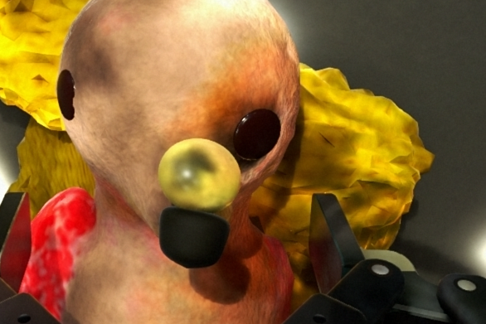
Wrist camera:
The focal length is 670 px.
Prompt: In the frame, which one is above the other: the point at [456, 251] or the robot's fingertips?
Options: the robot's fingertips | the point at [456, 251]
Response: the robot's fingertips

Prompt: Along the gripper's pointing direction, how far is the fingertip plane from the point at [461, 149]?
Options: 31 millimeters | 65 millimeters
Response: 65 millimeters

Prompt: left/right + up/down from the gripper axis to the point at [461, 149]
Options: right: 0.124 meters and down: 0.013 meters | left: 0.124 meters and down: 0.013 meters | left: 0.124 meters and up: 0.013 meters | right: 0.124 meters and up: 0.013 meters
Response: right: 0.124 meters and down: 0.013 meters

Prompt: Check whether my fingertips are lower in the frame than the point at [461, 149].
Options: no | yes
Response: yes

